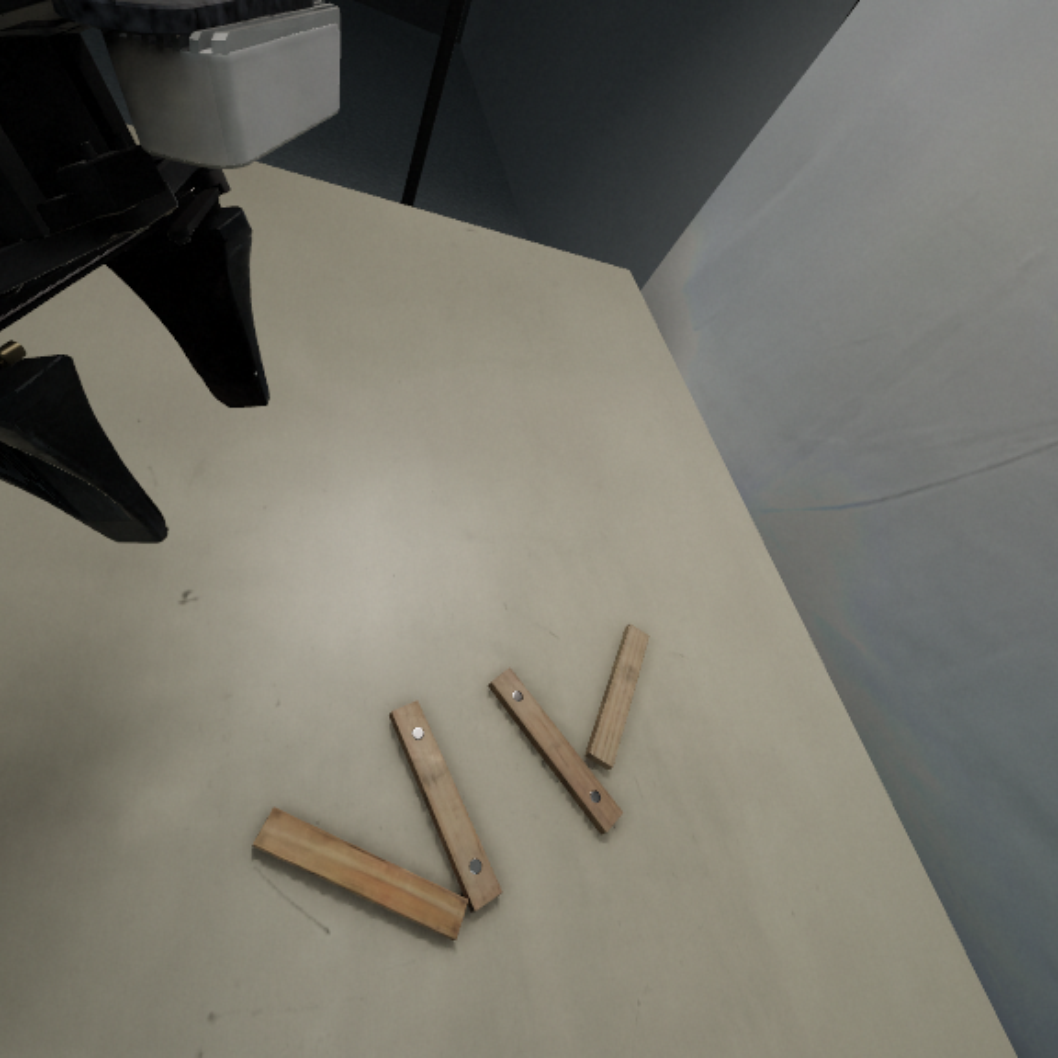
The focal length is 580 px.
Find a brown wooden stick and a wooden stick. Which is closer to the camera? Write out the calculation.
Brown wooden stick: at (355, 873), depth: about 28.2 cm
Wooden stick: at (414, 728), depth: about 33.2 cm
Compare the depths: 28.2 < 33.2
Closer to the camera: brown wooden stick
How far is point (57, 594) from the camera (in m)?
0.312
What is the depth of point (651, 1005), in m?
0.301
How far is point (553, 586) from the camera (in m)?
0.437
